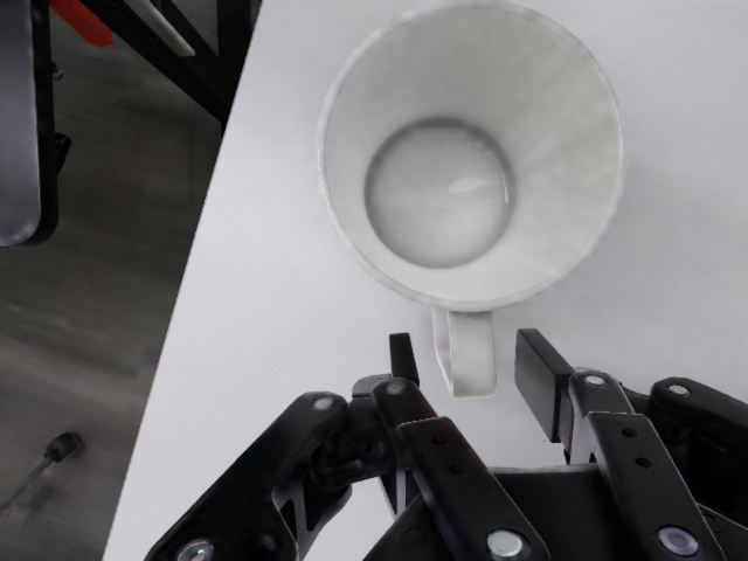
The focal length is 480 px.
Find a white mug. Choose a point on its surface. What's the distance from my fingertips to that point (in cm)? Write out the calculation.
Where the fingertips would meet: pixel (461, 354), depth ≈ 17.2 cm
White mug: pixel (517, 143), depth ≈ 20.3 cm
Ahead = object depth - fingertip depth = 20.3 - 17.2 = 3.1 cm
Right of the fingertips ≈ 3.0 cm
Down from the fingertips ≈ -8.5 cm
Total distance = sqrt(ahead^2 + right^2 + down^2) = sqrt(3.1^2 + 3.0^2 + (-8.5)^2) = 9.5 cm
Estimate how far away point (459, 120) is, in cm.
21.9
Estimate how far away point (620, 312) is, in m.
0.23
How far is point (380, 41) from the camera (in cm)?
14.4
